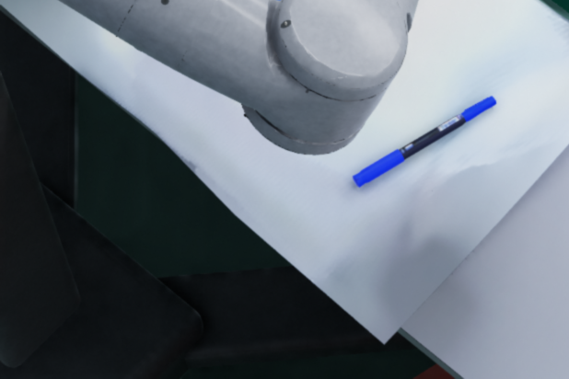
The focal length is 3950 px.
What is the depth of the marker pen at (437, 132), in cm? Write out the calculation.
Actual span: about 9.3 cm
Edge pixels: (402, 154), (495, 99)
Apparent span = sqrt((495 - 402)^2 + (154 - 99)^2) = 108 px
Distance = focal length * actual span / apparent span = 3950 * 9.3 / 108 = 340.1 cm
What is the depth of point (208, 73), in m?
2.880
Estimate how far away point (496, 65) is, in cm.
334.9
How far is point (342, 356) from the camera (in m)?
4.039
